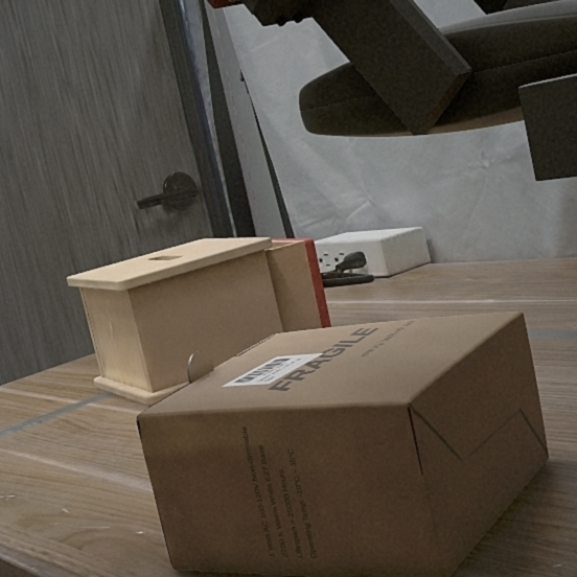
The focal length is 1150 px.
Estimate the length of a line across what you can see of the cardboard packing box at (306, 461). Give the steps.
Actual size: about 21.2 cm
Edges: (149, 477), (546, 439)
Size in the image = sqrt((546 - 149)^2 + (477 - 439)^2) = 399 px
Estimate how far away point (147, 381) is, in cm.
98.4
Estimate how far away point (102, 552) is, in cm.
65.2
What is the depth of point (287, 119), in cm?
150.6
